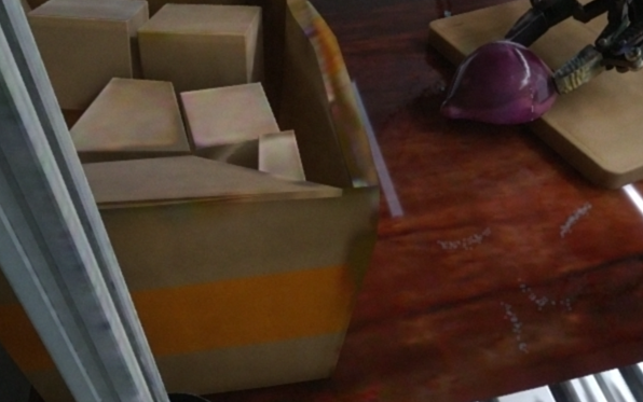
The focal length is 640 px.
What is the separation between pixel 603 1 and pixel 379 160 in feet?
0.733

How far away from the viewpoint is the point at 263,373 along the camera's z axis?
31.8 centimetres

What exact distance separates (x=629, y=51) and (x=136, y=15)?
326mm

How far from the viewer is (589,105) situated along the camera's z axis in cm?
47.8

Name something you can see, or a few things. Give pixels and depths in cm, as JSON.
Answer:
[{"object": "halved purple onion", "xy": [493, 87], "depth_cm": 45.4}]

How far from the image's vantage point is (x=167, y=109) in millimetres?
314

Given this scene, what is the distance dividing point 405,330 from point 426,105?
0.222 meters

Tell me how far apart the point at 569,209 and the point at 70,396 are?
0.318m

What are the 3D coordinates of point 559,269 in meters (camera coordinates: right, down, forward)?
(0.144, 0.042, 0.382)

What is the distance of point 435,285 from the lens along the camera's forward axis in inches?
14.78

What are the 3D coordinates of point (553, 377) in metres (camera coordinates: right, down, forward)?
(0.121, 0.092, 0.328)

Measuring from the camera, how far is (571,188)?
1.429 feet

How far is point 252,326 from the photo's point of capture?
290mm

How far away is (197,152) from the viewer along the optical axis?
11.60 inches

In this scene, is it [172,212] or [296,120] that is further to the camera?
[296,120]

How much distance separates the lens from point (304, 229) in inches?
9.97

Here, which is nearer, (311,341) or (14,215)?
(14,215)

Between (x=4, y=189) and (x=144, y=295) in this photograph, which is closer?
(x=4, y=189)
